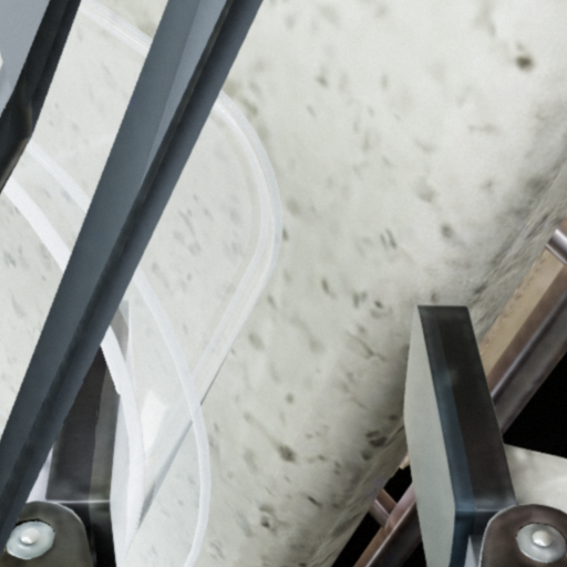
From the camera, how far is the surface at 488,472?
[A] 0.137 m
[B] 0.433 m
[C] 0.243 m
A
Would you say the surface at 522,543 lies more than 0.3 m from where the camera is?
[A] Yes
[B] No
B
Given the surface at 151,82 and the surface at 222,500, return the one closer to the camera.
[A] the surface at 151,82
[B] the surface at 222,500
A
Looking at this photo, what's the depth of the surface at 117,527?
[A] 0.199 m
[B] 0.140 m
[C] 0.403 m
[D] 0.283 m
B
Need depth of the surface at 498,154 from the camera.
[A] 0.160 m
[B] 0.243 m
A
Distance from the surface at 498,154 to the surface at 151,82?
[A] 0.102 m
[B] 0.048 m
A
